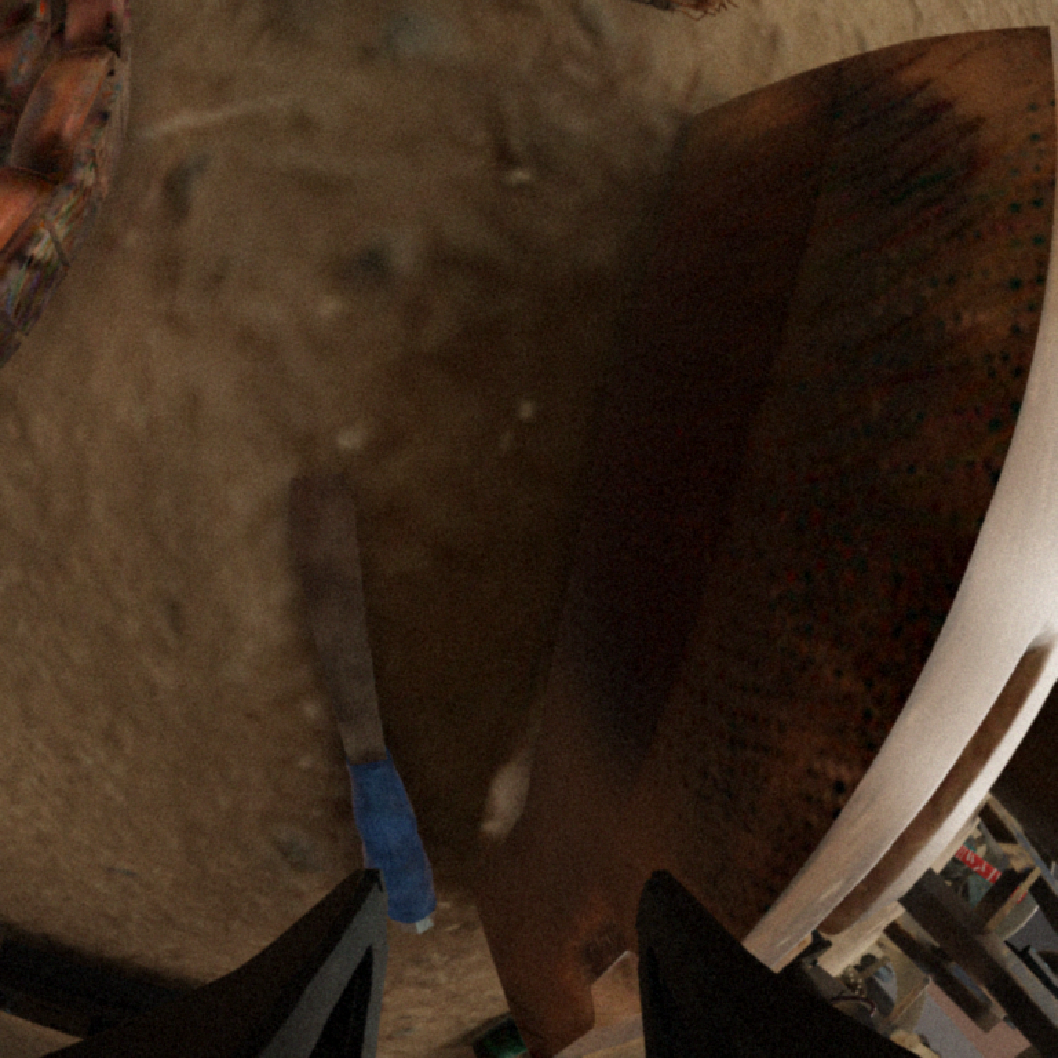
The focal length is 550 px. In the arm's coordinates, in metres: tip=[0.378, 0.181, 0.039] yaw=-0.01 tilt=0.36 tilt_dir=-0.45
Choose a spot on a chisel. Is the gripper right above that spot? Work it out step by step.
Chisel: pixel (332, 615)
Where the gripper would land: (417, 623)
Error right in the image: about -0.026 m
Error up in the image: about 0.013 m
Image right, in the arm's axes = (cos(yaw), sin(yaw)) = (cos(-0.01), sin(-0.01)) = (1.000, -0.010)
Image up, in the arm's axes = (-sin(yaw), cos(yaw)) = (0.010, 1.000)
Move = error right * image right + error up * image up = -0.026 * (1.000, -0.010) + 0.013 * (0.010, 1.000) = (-0.026, 0.013) m
New position = tip + move = (0.378, 0.181) + (-0.026, 0.013) = (0.352, 0.194) m
Length of the move = sqrt((-0.026)^2 + 0.013^2) = 0.029 m
Lined up (within 0.02 m)? 0.029 >= 0.02, so no
